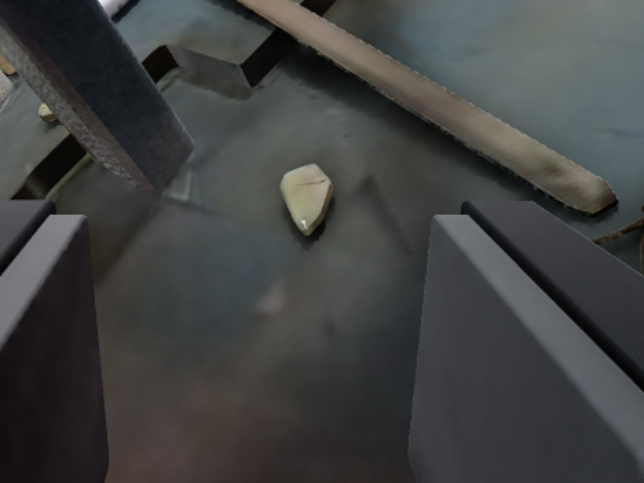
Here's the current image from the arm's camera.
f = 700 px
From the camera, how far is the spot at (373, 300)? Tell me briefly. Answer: Roughly 21.1 centimeters from the viewpoint.
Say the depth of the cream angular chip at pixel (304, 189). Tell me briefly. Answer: Around 23.5 centimeters.
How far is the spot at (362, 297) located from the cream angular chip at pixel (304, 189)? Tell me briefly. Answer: Straight line: 4.5 centimeters.
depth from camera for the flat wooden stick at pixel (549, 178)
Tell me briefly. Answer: Close to 21.0 centimeters.
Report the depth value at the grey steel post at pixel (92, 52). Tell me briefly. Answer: Roughly 23.0 centimeters from the viewpoint.
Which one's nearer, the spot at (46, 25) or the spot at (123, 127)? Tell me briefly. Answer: The spot at (46, 25), it seems.
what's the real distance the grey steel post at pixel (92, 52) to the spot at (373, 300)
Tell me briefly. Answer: approx 12.2 centimeters
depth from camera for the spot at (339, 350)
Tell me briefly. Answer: Maybe 20.4 centimeters.
